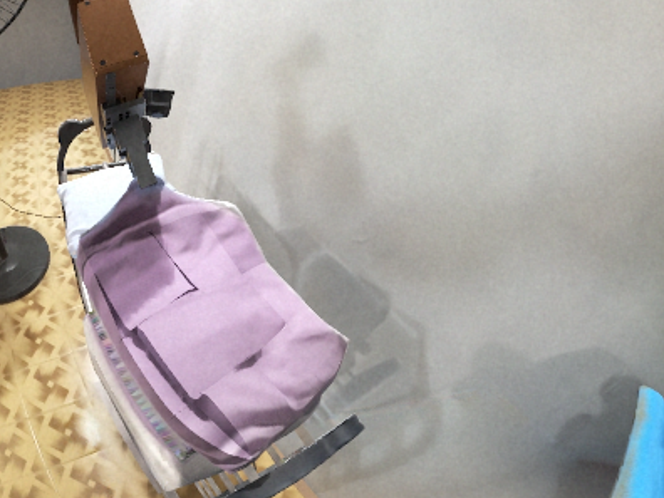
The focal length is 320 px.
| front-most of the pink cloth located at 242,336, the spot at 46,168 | the pink cloth located at 242,336 |
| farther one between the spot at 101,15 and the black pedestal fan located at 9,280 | the black pedestal fan located at 9,280 |
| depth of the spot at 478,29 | 26.1 cm |
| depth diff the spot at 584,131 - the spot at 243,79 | -29.8 cm |
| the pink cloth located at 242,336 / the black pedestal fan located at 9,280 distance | 112.3 cm |
